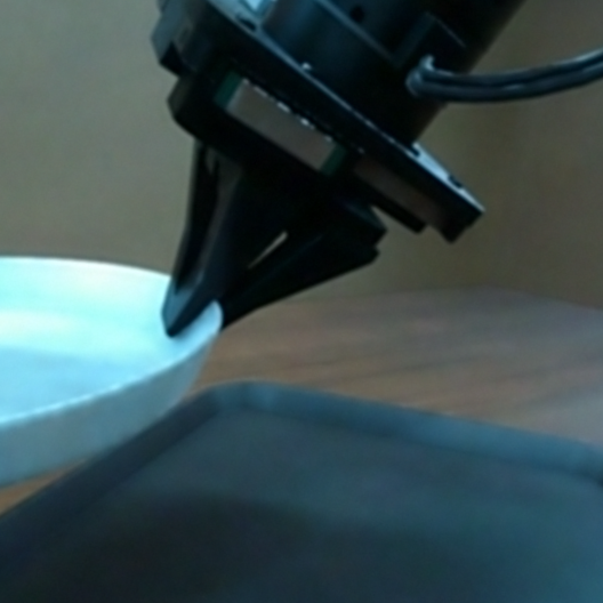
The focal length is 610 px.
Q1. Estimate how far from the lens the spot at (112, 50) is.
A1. 65 cm.

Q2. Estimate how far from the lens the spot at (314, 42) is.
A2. 17 cm.

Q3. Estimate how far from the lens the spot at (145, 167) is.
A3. 69 cm.

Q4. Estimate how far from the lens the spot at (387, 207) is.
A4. 21 cm.

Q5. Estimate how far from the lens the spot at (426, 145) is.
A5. 95 cm.

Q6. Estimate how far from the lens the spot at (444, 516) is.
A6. 32 cm.

